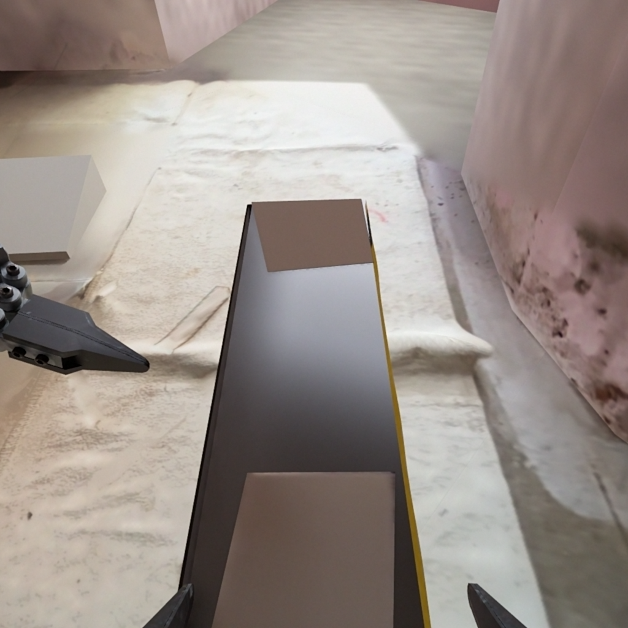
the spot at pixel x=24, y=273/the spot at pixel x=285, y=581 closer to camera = The spot at pixel x=285, y=581.
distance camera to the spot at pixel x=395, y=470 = 0.190 m.
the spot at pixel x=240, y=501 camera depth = 0.183 m.
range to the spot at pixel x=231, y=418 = 0.209 m.
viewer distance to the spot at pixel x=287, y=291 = 0.267 m.
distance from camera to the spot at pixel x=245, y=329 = 0.247 m.
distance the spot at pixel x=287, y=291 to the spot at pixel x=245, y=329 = 0.037 m.
